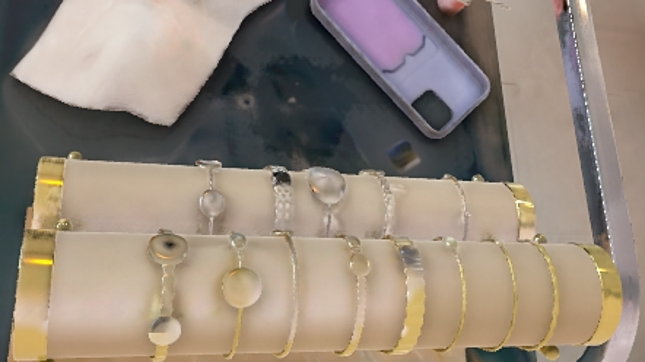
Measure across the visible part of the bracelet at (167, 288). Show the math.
Real size ≈ 5.1 cm
Edge pixels: (167, 228), (167, 348)
Size in pixels = 348 − 228 = 120 px
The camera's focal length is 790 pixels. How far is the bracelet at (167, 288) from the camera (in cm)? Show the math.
Distance = focal length × real size / size in pixels = 790 × 5.1 / 120 = 33.6 cm
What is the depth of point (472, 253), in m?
0.388
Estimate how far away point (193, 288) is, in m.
0.330
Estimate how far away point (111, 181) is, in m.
0.401
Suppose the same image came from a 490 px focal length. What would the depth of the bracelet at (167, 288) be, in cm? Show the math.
Distance = focal length × real size / size in pixels = 490 × 5.1 / 120 = 20.8 cm
